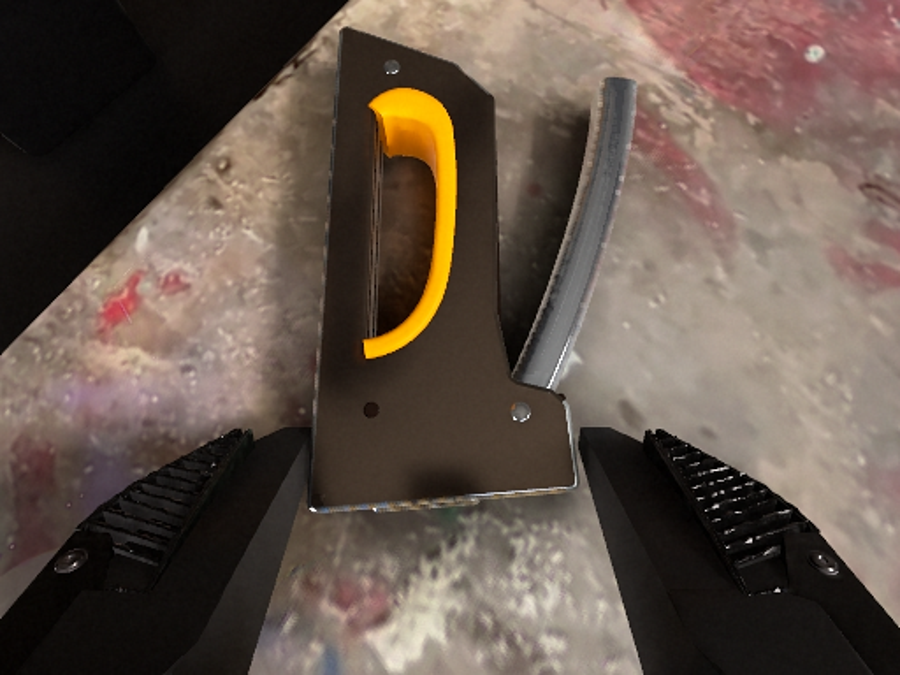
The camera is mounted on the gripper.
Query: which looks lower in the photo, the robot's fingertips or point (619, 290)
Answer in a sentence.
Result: The robot's fingertips are lower in the photo.
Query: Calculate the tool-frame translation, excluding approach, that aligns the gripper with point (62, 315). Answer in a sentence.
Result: Move the gripper 13.7 cm to the left and 2.5 cm up.
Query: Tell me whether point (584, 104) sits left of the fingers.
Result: no
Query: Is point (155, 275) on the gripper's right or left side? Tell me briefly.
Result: Left, that's it.
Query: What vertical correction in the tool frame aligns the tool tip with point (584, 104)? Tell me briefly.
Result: Just 9.3 cm up.
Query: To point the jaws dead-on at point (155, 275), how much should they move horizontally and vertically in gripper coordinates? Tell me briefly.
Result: It's 10.7 cm to the left and 3.7 cm up.
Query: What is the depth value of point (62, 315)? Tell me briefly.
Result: Roughly 18.3 cm.
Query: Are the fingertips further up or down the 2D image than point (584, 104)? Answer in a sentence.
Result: In the 2D image, the fingertips appear further down.
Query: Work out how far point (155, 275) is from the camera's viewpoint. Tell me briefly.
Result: Roughly 18.7 cm.
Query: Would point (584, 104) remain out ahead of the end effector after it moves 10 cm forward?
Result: no
